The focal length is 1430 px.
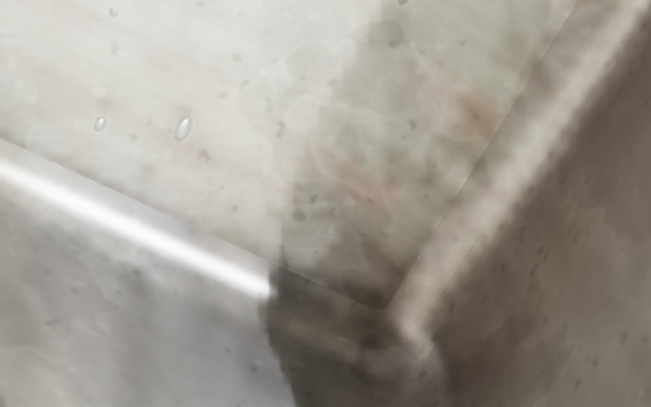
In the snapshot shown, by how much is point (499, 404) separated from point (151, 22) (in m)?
0.13

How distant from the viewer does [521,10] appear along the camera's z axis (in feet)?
1.17

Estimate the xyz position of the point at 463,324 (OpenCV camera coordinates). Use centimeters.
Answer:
(3.5, 3.1, 36.5)

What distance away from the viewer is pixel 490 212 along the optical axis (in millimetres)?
369

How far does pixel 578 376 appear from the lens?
0.980 ft

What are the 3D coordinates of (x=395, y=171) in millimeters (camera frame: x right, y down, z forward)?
(18, -8, 375)

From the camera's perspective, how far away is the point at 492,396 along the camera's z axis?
1.089 feet

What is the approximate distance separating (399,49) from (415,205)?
1.61 inches

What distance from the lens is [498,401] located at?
0.33 meters

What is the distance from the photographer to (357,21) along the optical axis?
1.201 ft

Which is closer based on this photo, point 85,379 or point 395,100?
point 85,379

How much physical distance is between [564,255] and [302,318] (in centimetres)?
8.0

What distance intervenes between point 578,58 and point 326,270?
3.35 inches

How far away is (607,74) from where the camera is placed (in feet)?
1.14

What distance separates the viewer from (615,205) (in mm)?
316

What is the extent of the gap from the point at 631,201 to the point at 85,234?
5.37 inches

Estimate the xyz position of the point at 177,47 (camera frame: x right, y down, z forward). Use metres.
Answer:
(-0.038, -0.040, 0.365)

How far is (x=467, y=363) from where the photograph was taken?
353 mm

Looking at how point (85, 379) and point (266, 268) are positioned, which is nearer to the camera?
point (85, 379)

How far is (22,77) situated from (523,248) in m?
0.13

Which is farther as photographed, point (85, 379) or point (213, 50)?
point (213, 50)
